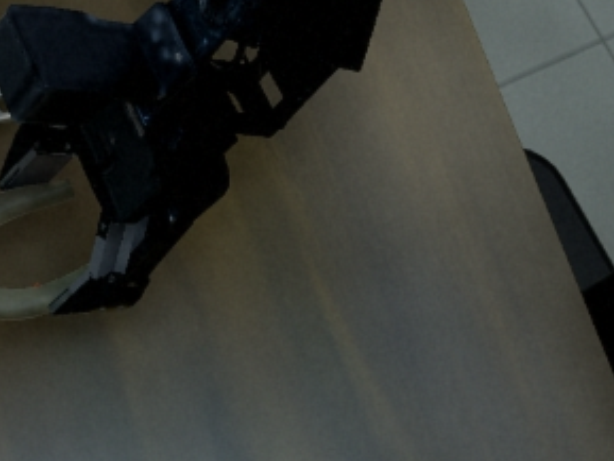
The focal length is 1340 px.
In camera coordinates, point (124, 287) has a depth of 0.712 meters.
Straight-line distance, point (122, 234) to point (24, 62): 0.155 meters.
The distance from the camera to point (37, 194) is 0.762 meters.
